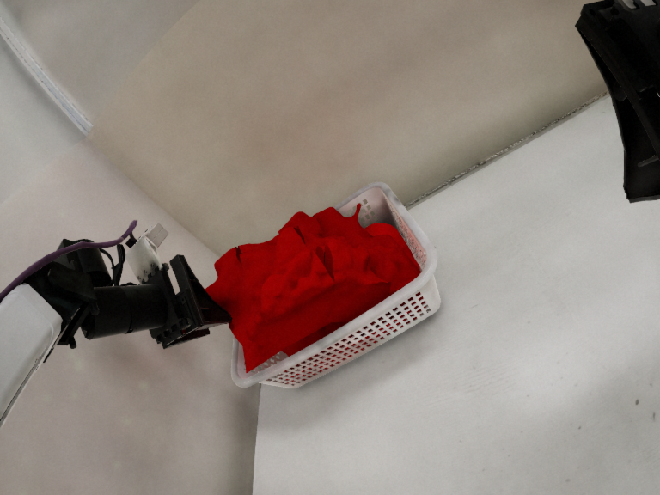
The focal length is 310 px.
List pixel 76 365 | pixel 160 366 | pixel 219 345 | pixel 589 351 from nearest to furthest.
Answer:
pixel 589 351, pixel 76 365, pixel 160 366, pixel 219 345

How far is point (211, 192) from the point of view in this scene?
0.57 meters

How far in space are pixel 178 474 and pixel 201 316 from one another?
26.7 centimetres

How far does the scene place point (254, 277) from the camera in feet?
1.36

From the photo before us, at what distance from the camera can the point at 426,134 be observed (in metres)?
0.53

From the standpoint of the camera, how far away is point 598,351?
0.23 metres

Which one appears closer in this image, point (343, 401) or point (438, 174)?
point (343, 401)

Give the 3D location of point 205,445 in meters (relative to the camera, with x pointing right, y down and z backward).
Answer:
(-0.204, 0.326, -0.400)

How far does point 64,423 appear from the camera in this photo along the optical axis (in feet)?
0.77

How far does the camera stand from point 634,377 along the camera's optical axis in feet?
0.60

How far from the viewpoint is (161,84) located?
0.43 meters

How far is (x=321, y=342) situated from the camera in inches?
13.80

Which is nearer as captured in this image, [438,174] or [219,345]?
[219,345]

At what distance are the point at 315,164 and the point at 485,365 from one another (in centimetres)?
44.3

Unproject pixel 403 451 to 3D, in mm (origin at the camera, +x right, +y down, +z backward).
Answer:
(88, 245, -303)

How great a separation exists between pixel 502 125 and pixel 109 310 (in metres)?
0.71

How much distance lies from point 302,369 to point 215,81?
480 millimetres
